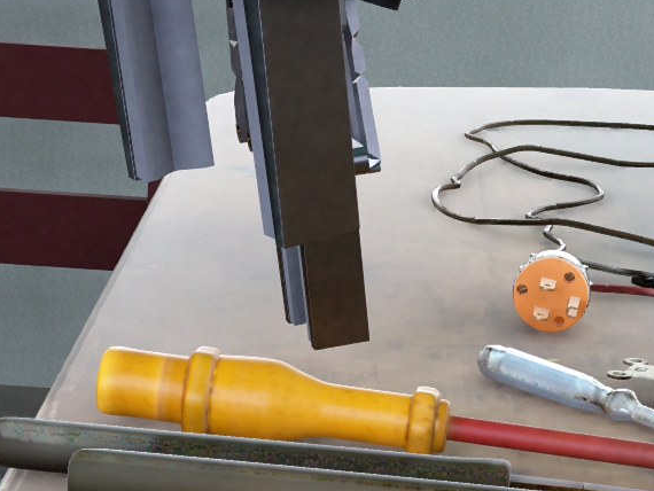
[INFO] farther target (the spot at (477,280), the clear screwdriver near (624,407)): spot at (477,280)
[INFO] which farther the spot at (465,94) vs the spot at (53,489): spot at (465,94)
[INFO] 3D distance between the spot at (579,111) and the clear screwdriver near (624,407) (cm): 81.2
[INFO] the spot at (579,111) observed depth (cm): 180.5
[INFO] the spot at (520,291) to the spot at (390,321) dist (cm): 5.5
